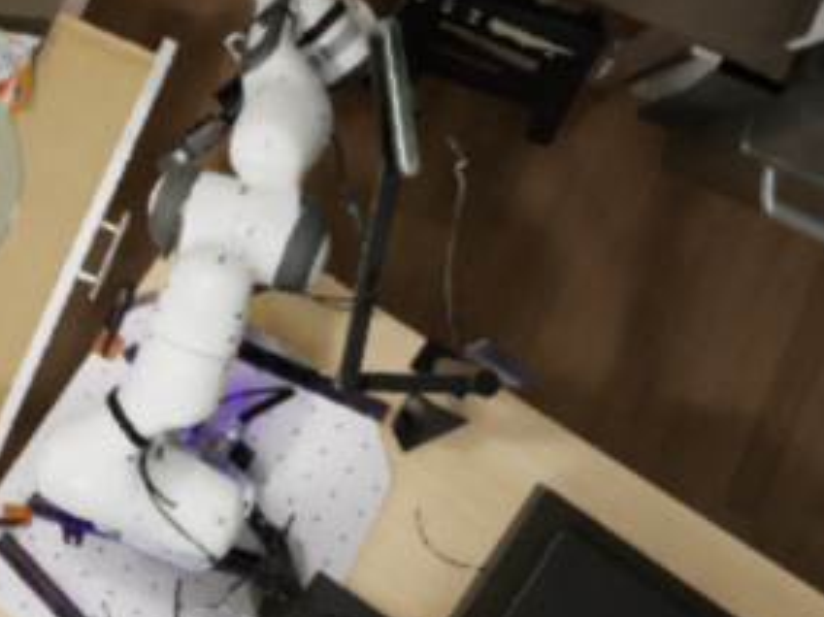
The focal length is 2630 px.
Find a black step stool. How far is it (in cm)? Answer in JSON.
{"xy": [493, 45], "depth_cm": 410.7}
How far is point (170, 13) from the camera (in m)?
4.430
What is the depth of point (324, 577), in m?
3.419
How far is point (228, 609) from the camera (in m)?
3.363
